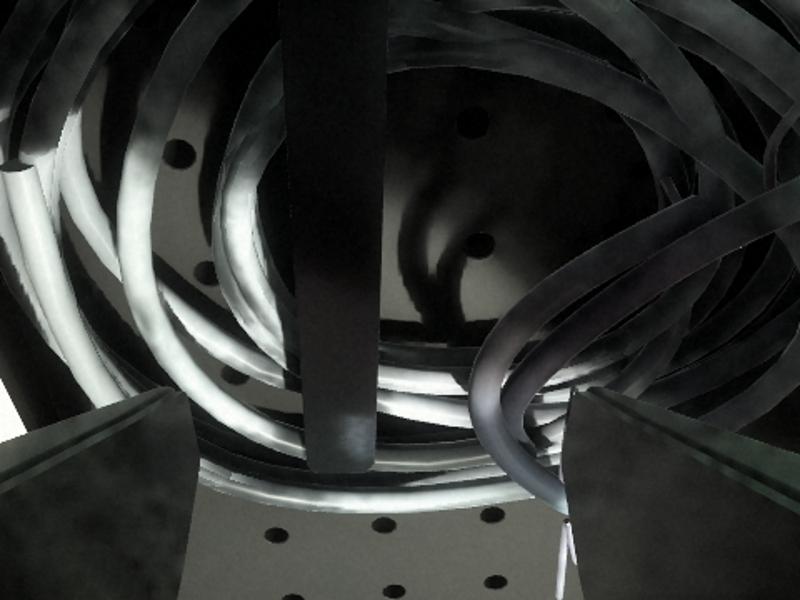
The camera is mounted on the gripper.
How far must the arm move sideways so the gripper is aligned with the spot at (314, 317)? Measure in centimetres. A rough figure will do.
left: 1

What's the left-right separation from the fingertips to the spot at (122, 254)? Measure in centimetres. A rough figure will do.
left: 4

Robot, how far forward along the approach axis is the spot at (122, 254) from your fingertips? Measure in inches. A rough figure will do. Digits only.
2

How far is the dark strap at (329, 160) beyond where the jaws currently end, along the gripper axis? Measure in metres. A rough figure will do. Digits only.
0.04

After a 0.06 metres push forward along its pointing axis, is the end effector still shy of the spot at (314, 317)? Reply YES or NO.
NO

